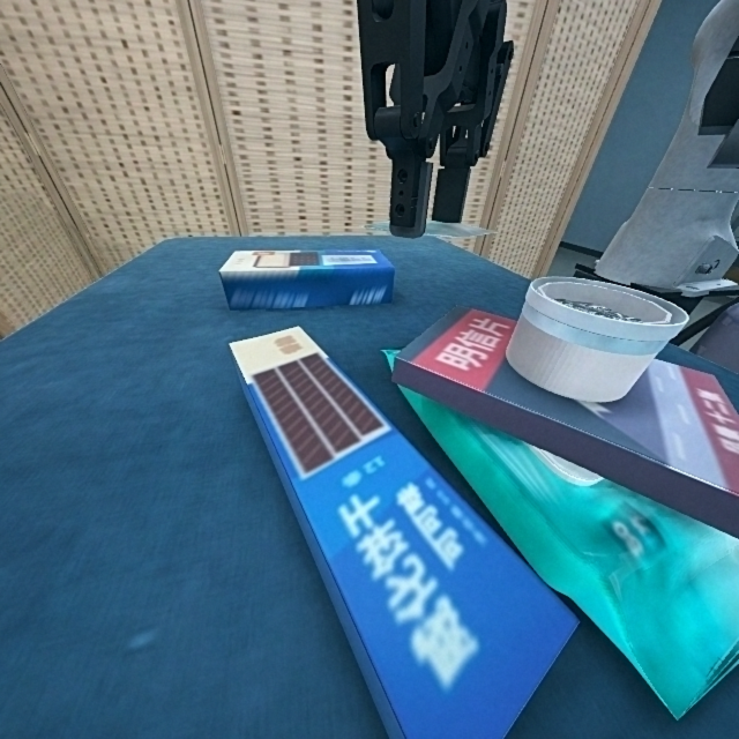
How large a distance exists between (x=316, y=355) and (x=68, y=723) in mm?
169

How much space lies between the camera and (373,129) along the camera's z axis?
129 millimetres

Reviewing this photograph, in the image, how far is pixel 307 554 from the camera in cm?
12.8

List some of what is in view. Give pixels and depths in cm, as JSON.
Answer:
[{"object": "small white container", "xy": [539, 350], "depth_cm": 12.5}, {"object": "pale green small packet", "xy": [454, 228], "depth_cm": 17.0}, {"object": "postcard box", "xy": [650, 452], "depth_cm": 10.1}]

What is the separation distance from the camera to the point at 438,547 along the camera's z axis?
0.302 ft

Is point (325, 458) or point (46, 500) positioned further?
point (46, 500)

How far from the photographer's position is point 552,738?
3.49 inches

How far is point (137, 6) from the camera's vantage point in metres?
0.634

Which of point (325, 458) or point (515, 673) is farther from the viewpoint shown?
point (325, 458)

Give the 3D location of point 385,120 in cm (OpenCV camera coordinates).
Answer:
(0.7, -11.5, 12.4)

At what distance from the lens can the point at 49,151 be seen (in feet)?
2.473

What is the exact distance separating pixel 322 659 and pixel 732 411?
0.205m

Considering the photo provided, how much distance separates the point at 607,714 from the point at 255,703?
0.121 m

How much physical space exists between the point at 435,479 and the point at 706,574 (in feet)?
0.364

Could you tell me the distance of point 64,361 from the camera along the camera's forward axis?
0.789 ft

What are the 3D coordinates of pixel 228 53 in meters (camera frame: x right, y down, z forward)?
(-0.375, -0.836, 0.715)

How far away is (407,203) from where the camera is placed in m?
0.152

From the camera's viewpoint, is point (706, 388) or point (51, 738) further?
point (706, 388)
